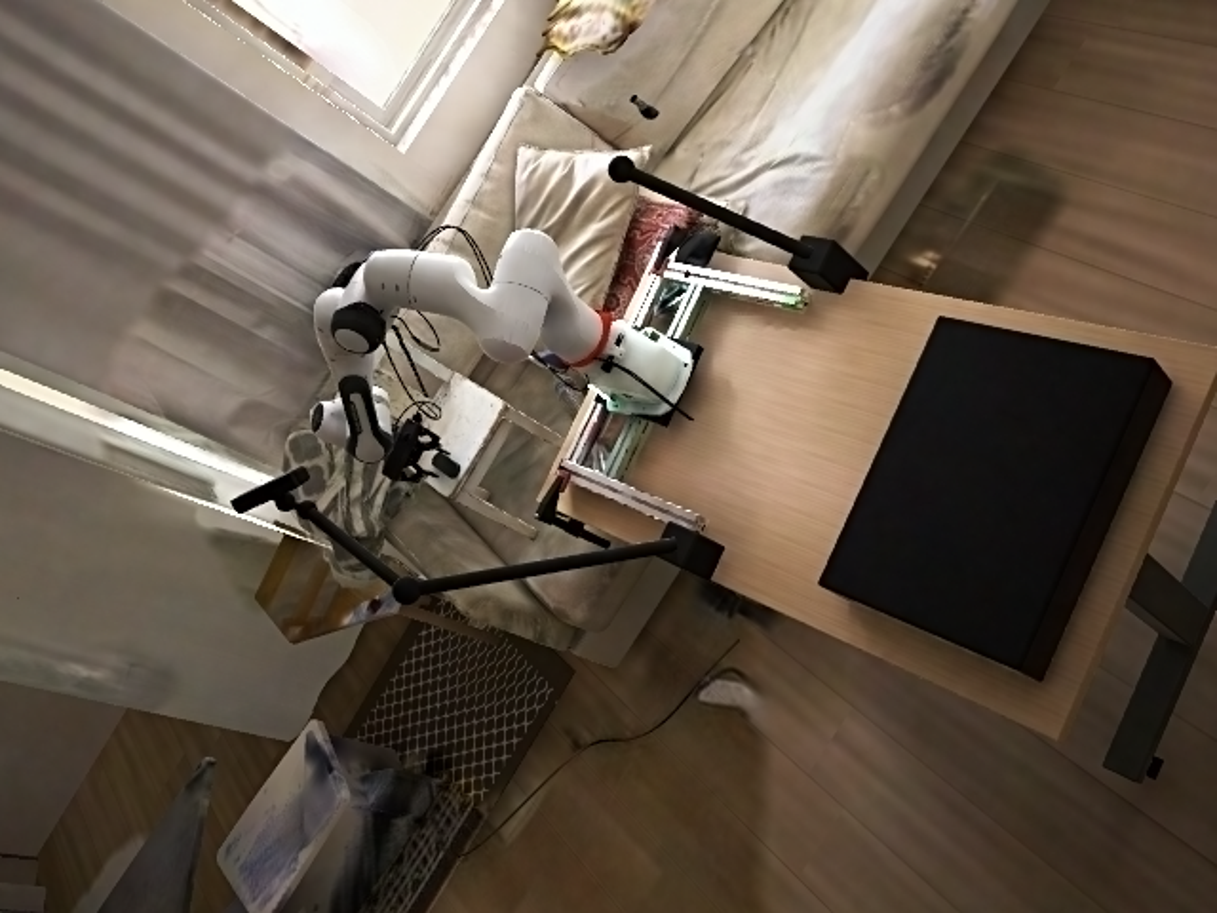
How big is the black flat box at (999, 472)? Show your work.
True size ~ 48.1 cm
Edge pixels: (929, 634), (1058, 338)
Size in the image = sqrt((1058 - 929)**2 + (634 - 338)**2) = 323 px
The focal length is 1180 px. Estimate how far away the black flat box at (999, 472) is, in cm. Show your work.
Distance = focal length * true size / size in the image = 1180 * 48.1 / 323 = 175.7 cm
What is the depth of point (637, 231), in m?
2.93
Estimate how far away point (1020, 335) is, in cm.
180.4
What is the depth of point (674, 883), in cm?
284.3
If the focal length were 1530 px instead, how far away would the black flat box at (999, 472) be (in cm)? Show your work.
Distance = focal length * true size / size in the image = 1530 * 48.1 / 323 = 227.8 cm
